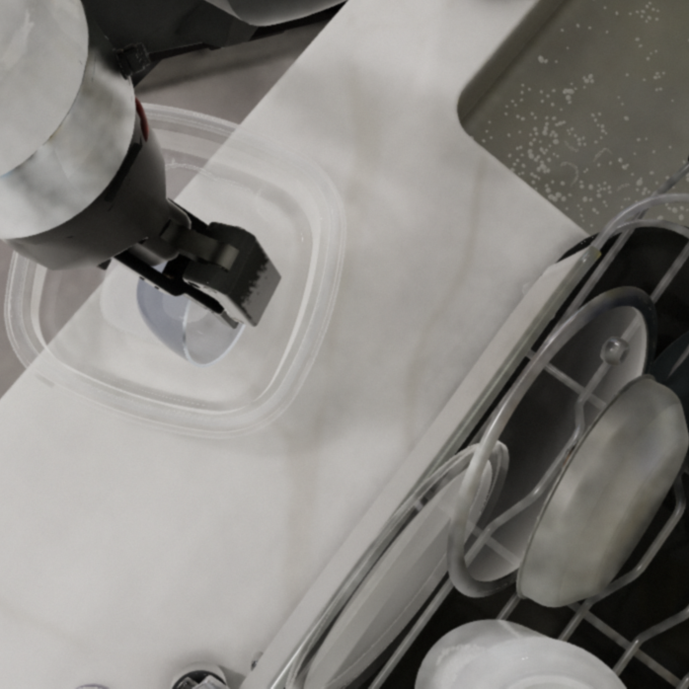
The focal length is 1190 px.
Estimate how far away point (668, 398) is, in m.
0.538
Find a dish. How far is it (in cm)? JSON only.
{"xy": [583, 495], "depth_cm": 50.8}
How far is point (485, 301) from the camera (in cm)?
66.8
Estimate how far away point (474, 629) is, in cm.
56.6
